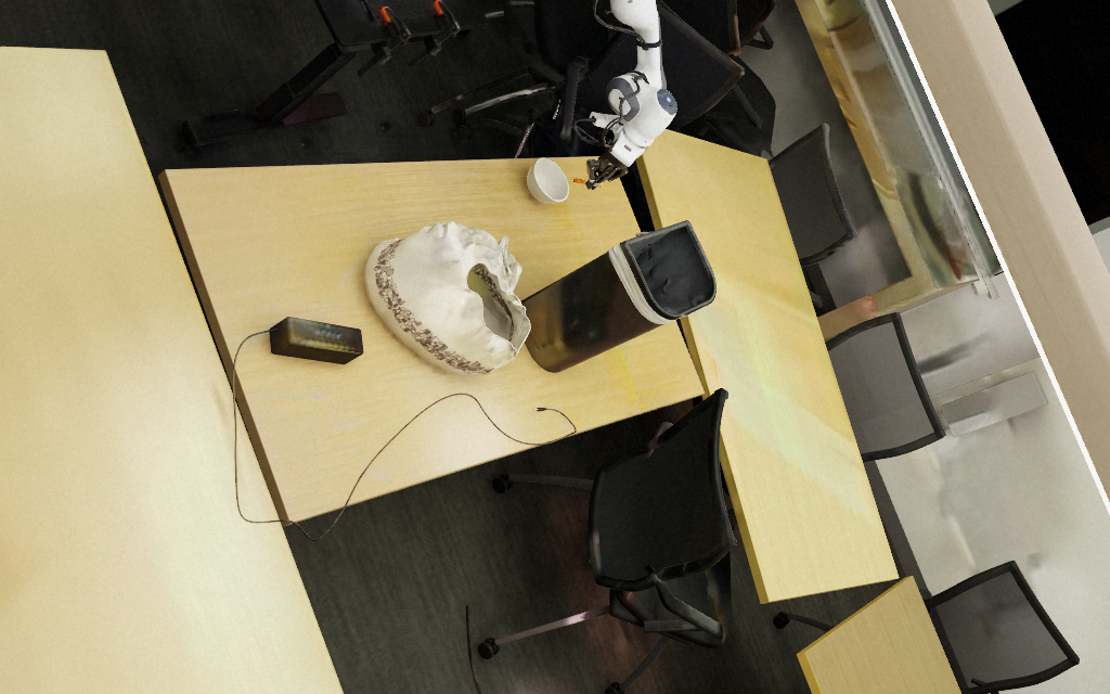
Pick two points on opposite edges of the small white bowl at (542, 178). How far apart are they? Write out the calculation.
Actual size ≈ 13.1 cm
Opposite edges: (531, 166), (564, 199)
Apparent size = √((564 - 531)² + (199 - 166)²) = 47 px
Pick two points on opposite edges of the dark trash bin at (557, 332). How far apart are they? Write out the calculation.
Actual size ≈ 21.1 cm
Opposite edges: (561, 278), (603, 352)
Apparent size = √((603 - 561)² + (352 - 278)²) = 85 px
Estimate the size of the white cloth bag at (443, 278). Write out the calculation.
Actual size ≈ 36.0 cm
Opposite edges: (426, 225), (476, 376)
Apparent size = √((476 - 426)² + (376 - 225)²) = 159 px
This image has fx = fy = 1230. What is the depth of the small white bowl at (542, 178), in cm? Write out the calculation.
Depth = focal length × actual size / apparent size = 1230 × 13.1 / 47 = 342.8 cm
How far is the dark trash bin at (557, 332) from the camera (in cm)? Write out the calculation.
Depth = focal length × actual size / apparent size = 1230 × 21.1 / 85 = 305.3 cm
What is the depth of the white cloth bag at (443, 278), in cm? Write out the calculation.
Depth = focal length × actual size / apparent size = 1230 × 36.0 / 159 = 278.5 cm
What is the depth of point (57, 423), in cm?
212.8
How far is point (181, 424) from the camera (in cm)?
229.8
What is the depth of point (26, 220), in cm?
222.8
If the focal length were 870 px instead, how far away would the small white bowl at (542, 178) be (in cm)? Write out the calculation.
Depth = focal length × actual size / apparent size = 870 × 13.1 / 47 = 242.5 cm
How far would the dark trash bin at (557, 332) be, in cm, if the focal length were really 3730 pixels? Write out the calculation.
Depth = focal length × actual size / apparent size = 3730 × 21.1 / 85 = 925.9 cm
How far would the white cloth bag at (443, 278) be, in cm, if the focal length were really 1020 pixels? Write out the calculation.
Depth = focal length × actual size / apparent size = 1020 × 36.0 / 159 = 230.9 cm
